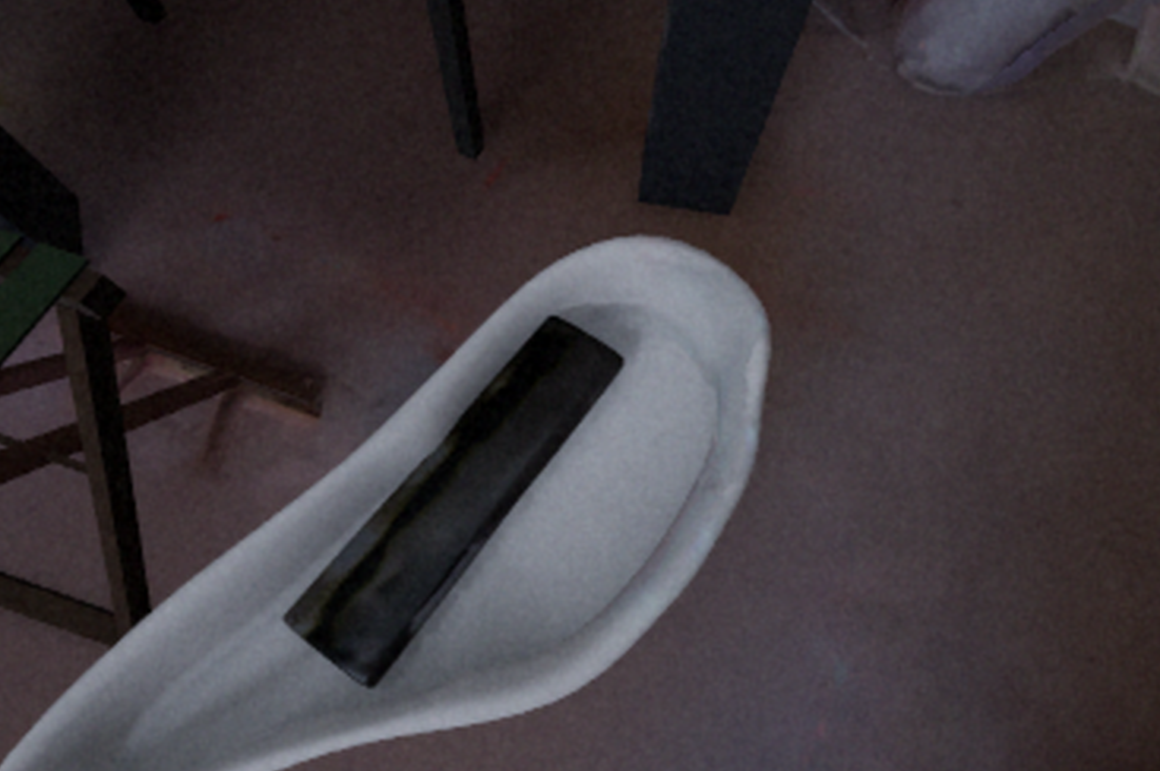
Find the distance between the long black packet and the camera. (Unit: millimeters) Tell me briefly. Its depth is about 460 mm.
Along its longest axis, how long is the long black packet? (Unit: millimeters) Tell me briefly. 323 mm, roughly.
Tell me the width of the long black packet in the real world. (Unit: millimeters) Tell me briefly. Best guess: 82 mm.
